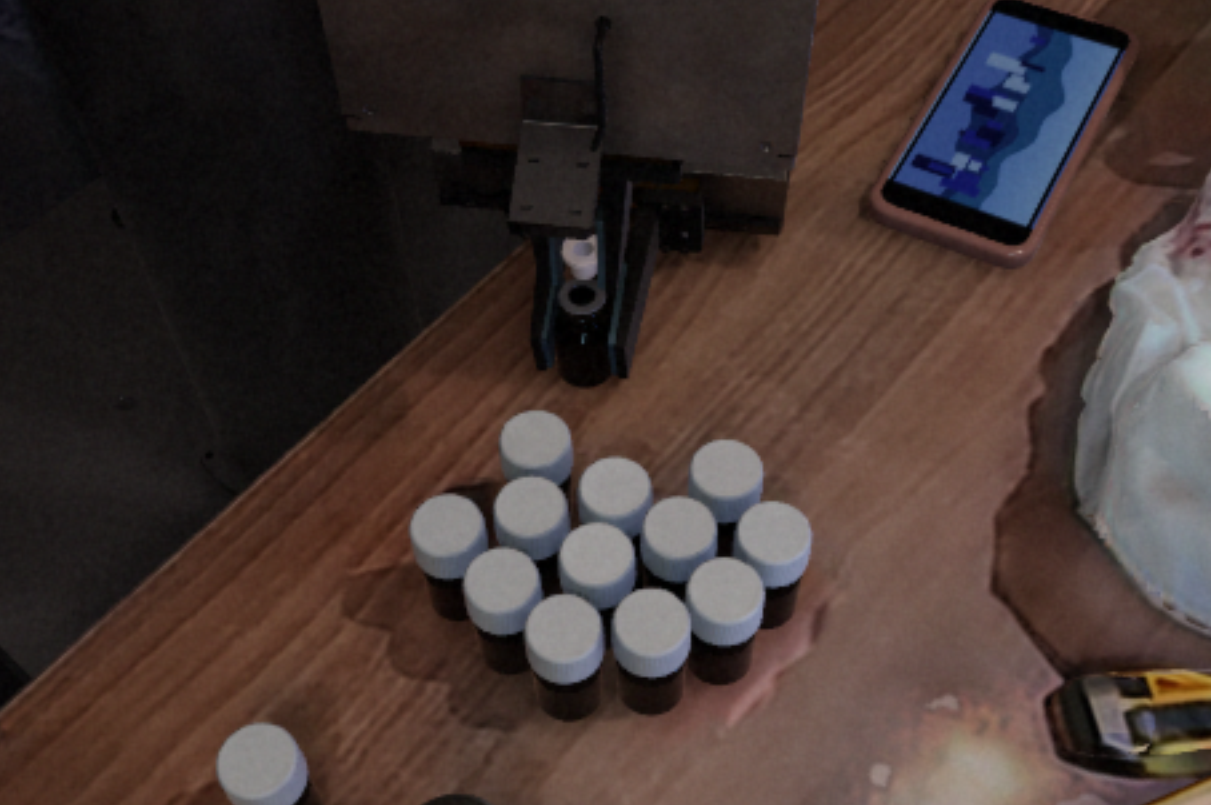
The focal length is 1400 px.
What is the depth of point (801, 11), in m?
0.405
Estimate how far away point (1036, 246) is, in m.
0.611
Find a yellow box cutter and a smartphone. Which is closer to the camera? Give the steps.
Yellow box cutter: pixel (1113, 699), depth ≈ 49.0 cm
Smartphone: pixel (1009, 97), depth ≈ 66.0 cm
Comparison: 49.0 < 66.0
Closer: yellow box cutter
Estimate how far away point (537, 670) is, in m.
0.478
